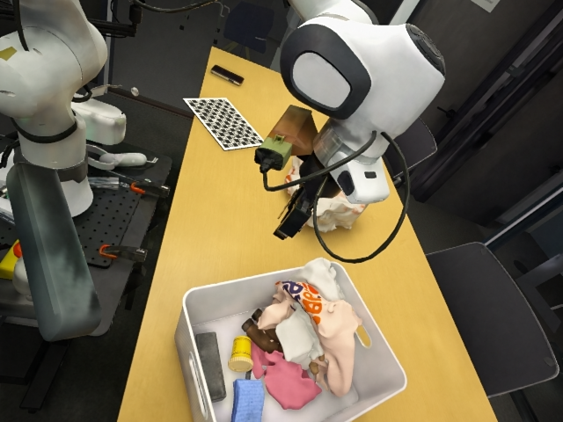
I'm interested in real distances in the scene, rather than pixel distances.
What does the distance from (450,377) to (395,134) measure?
2.636 feet

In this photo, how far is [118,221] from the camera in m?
0.826

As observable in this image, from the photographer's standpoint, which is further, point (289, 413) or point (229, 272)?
point (229, 272)

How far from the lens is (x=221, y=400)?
61.4 centimetres

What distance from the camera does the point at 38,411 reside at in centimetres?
124.3

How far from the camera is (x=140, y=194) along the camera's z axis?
0.910 metres

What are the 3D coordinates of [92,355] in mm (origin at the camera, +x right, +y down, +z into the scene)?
(-835, 640, 1435)

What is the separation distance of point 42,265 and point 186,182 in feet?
2.440

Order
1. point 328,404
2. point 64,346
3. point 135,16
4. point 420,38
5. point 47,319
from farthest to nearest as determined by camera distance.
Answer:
point 64,346 → point 135,16 → point 328,404 → point 420,38 → point 47,319

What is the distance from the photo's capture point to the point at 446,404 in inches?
32.27

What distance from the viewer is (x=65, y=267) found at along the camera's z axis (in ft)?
0.843

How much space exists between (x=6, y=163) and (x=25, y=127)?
0.147m

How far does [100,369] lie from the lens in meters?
1.413

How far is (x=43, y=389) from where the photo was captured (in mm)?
1224

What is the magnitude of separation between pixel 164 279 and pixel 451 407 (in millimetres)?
783

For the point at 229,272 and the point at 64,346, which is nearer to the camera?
the point at 229,272

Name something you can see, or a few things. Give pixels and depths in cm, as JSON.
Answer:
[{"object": "printed cloth", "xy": [329, 327], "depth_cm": 62.7}, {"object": "white towel", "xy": [295, 330], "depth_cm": 65.3}, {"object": "blue sponge", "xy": [248, 397], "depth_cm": 62.1}, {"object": "yellow can", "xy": [243, 345], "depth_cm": 66.6}, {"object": "pink cloth", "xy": [291, 384], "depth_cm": 66.7}]

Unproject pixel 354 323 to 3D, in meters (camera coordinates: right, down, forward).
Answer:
(0.154, 0.238, 0.688)
